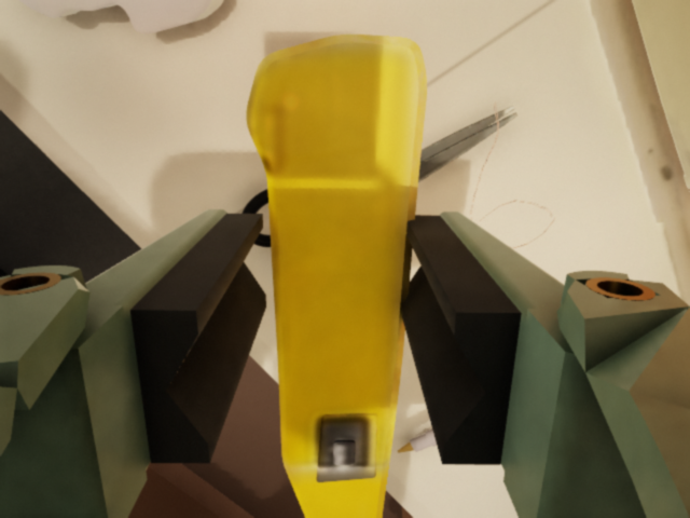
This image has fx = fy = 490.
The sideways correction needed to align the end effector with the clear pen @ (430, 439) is 47 mm to the right.
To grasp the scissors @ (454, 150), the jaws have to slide right.
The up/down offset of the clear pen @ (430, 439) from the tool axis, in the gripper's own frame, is 133 mm down.
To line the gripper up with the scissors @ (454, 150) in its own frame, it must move 16 mm up.
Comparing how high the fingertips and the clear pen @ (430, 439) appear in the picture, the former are higher.
